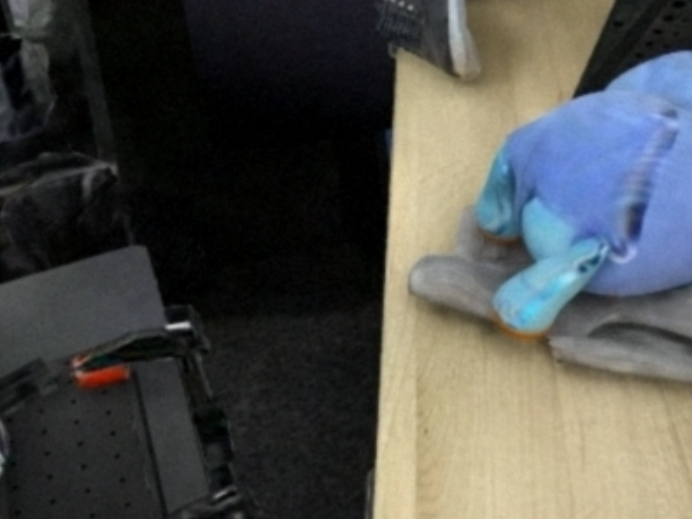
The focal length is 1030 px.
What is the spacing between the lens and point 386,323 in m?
0.688

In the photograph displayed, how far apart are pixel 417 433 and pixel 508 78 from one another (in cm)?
44.9

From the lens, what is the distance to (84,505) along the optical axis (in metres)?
0.740

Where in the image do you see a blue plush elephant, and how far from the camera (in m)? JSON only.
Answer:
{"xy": [643, 213], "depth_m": 0.554}

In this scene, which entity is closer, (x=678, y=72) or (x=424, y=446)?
(x=424, y=446)

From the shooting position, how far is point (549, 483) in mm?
560

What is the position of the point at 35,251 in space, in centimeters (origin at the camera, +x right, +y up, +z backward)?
(-61.3, 1.6, -206.2)

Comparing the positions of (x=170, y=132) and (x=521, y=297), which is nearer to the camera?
(x=521, y=297)

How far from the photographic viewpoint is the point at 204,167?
2061 millimetres

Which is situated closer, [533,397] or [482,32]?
[533,397]

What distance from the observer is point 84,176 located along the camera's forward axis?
2102mm

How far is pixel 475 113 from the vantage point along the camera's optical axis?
901 mm

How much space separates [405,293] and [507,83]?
0.312 meters

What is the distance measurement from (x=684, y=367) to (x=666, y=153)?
0.423ft

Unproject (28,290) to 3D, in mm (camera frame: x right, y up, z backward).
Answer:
(-301, -29, -990)

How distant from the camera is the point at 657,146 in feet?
1.833

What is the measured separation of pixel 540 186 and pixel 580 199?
30mm

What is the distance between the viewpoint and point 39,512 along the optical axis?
2.433ft
